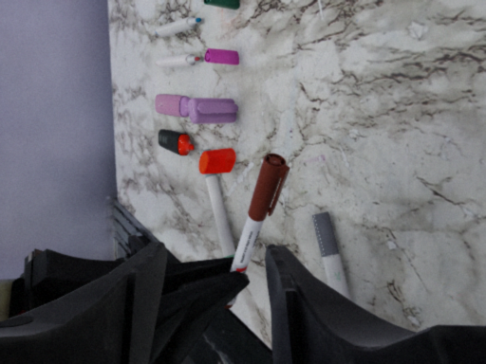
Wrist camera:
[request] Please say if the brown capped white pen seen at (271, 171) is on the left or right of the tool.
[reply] Right.
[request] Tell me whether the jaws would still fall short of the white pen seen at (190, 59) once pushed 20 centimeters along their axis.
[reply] Yes.
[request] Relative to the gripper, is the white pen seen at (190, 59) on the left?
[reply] Yes.
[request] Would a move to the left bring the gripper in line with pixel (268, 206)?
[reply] No.
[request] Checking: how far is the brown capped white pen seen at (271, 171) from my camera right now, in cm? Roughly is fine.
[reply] Around 18 centimeters.
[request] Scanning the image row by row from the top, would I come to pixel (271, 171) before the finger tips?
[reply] Yes.
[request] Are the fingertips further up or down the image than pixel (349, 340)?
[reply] Up.
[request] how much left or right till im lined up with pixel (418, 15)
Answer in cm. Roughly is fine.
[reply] 10 centimeters right.
